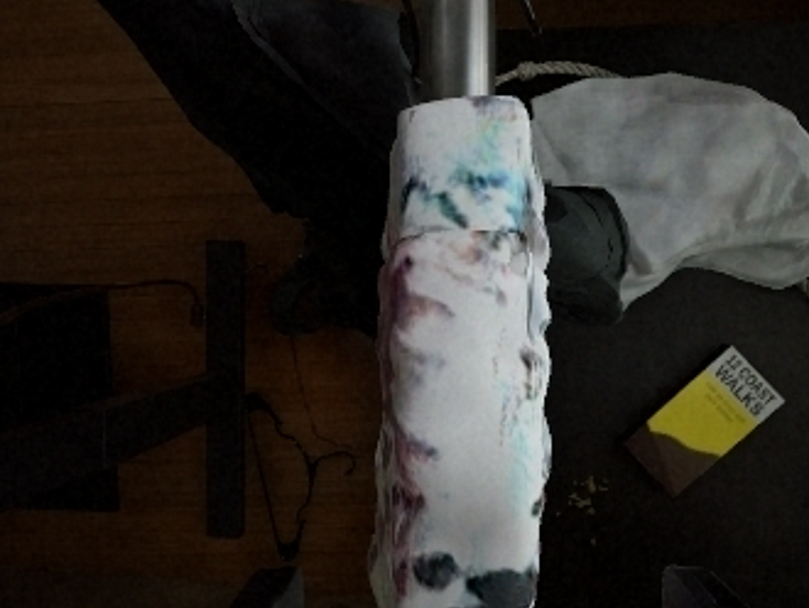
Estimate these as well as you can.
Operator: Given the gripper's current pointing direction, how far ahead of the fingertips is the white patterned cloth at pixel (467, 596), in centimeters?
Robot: about 3 cm
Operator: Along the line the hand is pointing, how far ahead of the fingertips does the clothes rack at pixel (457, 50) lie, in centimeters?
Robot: about 3 cm
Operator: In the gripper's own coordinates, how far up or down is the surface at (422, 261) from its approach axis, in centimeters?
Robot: up 6 cm
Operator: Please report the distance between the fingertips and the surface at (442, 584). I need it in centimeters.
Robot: about 4 cm
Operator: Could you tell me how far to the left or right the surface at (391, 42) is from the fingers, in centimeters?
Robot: left 3 cm
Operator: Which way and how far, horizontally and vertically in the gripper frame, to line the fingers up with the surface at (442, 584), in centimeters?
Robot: left 1 cm; down 2 cm
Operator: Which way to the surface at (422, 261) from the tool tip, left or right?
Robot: left
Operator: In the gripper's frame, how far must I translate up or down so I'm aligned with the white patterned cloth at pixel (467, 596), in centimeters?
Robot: down 2 cm
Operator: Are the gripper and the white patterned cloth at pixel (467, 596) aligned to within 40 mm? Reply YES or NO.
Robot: YES
